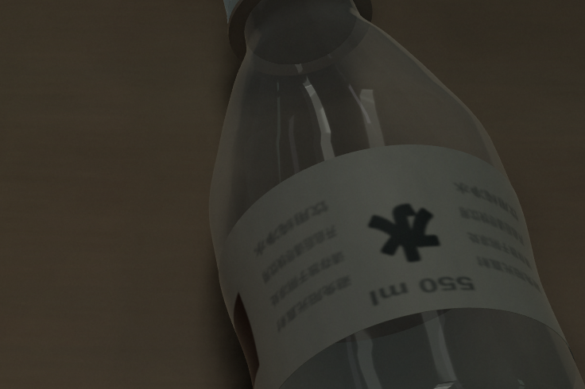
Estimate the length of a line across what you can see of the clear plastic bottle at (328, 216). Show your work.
True size: about 5.7 cm
Opposite edges: (215, 257), (499, 156)
Apparent size = sqrt((499 - 215)^2 + (257 - 156)^2) = 301 px
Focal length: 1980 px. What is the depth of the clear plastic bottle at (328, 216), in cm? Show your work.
Distance from the camera = focal length * true size / apparent size = 1980 * 5.7 / 301 = 37.5 cm
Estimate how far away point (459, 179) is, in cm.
36.5
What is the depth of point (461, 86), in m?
0.46
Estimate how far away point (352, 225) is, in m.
0.36
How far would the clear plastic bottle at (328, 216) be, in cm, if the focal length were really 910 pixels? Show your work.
Distance from the camera = focal length * true size / apparent size = 910 * 5.7 / 301 = 17.2 cm
